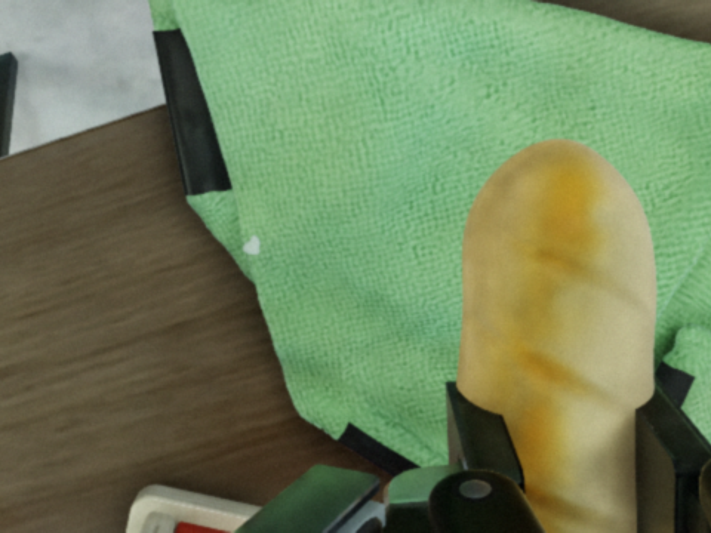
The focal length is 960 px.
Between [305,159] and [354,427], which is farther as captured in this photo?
[354,427]

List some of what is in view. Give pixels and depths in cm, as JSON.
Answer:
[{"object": "bread roll", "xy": [569, 209], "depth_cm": 13.5}]

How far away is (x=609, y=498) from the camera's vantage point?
14.8cm

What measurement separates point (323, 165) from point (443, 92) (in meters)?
0.039

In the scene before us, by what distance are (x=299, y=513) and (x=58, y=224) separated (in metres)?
0.207

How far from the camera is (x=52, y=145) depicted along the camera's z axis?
11.33 inches

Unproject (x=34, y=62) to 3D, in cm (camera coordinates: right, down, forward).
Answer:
(-32.8, -20.8, 98.4)

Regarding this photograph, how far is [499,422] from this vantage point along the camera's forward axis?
0.476 ft

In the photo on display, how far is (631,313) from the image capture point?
0.141 meters

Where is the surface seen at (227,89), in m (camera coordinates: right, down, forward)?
(-0.036, -0.050, 0.268)

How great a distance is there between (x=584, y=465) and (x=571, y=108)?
0.499 feet

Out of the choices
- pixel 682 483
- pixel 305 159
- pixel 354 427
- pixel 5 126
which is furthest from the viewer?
pixel 5 126

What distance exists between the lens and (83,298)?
0.986 feet

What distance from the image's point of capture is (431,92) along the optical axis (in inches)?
10.51

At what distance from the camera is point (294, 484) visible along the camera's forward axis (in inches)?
4.59

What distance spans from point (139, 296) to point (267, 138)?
0.068 meters

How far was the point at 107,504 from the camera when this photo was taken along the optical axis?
0.320 m

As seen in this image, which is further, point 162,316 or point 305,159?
point 162,316
